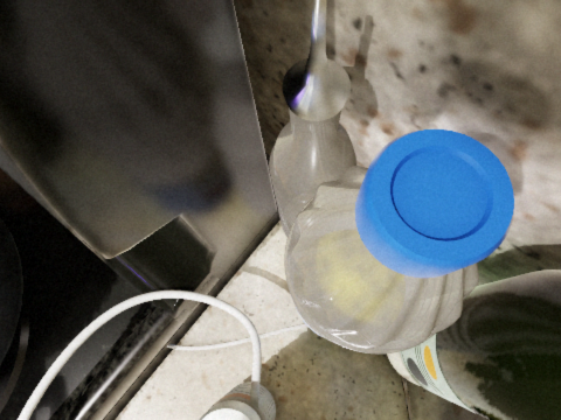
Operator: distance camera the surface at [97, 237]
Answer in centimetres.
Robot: It's roughly 15.5 cm from the lens.
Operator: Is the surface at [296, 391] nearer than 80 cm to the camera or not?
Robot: Yes
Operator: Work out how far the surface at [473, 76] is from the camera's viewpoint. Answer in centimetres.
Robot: It's about 15.1 cm away.
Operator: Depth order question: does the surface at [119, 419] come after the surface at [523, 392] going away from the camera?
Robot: Yes
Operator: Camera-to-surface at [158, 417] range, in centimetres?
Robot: 34.0 cm from the camera.
